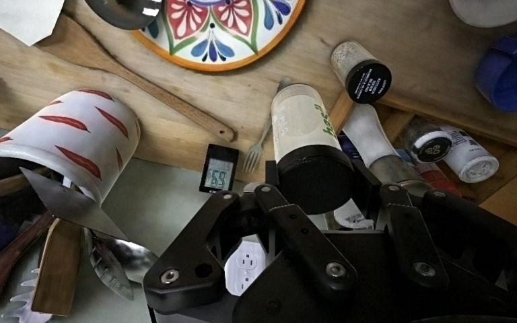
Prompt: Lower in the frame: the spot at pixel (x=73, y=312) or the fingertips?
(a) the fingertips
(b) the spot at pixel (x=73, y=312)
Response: b

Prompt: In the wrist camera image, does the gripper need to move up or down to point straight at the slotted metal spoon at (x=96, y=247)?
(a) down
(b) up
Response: a

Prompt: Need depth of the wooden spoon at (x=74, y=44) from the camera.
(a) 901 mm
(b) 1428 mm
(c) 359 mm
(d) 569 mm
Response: c

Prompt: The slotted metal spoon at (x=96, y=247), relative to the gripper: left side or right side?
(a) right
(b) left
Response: b

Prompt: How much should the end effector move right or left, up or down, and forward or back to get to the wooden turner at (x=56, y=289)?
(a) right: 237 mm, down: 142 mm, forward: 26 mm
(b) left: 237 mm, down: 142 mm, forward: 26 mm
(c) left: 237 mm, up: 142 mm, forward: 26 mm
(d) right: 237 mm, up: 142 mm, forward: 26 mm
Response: b

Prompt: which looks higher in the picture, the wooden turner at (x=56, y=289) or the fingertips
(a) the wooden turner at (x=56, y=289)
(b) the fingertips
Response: b

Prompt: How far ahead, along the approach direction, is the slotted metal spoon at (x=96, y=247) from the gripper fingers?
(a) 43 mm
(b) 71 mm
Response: b

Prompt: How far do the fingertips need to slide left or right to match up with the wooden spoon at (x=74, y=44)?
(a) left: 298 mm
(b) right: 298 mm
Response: a

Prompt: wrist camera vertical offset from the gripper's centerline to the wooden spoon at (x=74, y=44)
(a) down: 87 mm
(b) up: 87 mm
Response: b

